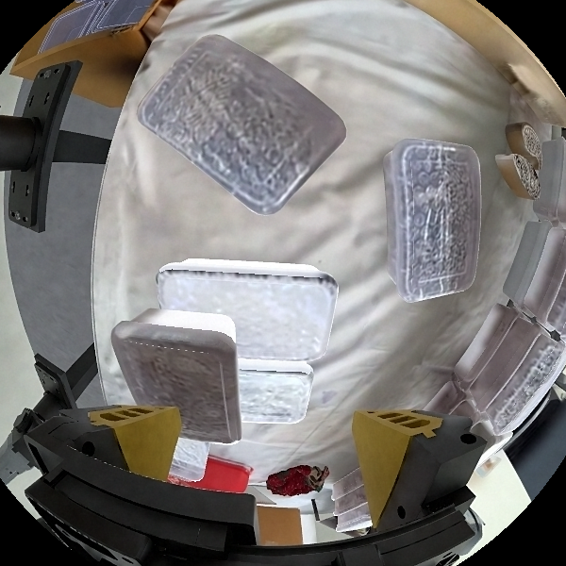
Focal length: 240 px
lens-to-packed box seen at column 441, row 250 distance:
16 centimetres
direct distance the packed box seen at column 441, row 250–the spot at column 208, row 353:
19 centimetres
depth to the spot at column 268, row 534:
41 centimetres
